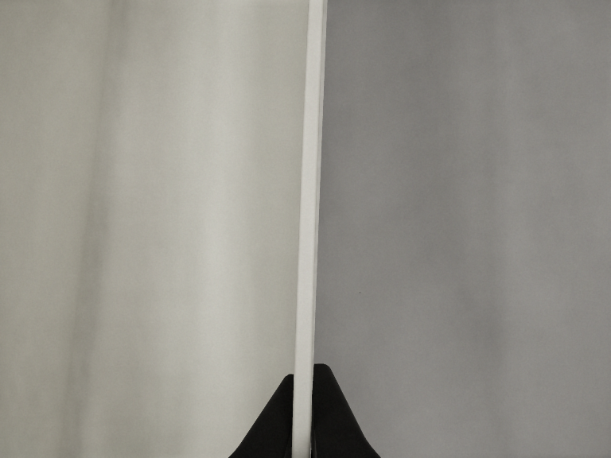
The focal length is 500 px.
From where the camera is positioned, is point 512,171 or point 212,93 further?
point 512,171

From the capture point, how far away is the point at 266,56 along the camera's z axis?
0.190 meters

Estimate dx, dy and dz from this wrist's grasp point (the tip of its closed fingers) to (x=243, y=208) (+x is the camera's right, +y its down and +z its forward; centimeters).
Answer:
(-2.3, -4.3, 6.8)

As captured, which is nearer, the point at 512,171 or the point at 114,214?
the point at 114,214

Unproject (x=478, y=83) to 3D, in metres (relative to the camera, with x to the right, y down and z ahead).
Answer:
(0.074, -0.062, 0.217)

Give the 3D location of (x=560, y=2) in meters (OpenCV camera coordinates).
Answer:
(0.111, -0.099, 0.220)

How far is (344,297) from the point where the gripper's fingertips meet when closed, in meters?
0.095

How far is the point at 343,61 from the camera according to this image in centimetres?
22.3

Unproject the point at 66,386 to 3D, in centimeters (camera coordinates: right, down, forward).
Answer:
(-8.0, 5.2, 16.8)

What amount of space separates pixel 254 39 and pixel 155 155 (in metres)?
0.058

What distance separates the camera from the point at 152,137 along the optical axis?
0.188 m

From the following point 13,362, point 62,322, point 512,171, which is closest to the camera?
point 13,362

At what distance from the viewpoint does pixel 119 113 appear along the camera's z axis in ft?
0.625

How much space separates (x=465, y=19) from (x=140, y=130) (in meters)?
0.147

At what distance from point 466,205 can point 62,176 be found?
152mm

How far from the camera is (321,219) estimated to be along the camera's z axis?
212 mm

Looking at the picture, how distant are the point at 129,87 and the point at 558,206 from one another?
0.176 meters

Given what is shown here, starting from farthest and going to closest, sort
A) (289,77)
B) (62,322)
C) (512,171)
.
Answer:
(512,171) → (289,77) → (62,322)

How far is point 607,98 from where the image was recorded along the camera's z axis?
0.212 metres

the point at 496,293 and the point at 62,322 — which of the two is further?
the point at 496,293

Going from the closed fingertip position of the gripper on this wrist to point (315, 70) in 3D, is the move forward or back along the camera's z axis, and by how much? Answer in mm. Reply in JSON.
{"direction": "back", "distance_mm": 25}

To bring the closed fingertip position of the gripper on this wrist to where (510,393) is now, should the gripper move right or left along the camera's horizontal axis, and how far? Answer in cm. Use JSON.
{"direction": "right", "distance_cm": 7.9}

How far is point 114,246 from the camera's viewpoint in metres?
0.182

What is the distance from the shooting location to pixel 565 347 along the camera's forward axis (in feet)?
0.647

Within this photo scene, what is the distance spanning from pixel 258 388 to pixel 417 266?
0.081m

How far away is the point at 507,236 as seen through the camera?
206mm

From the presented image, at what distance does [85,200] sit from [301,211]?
121 millimetres
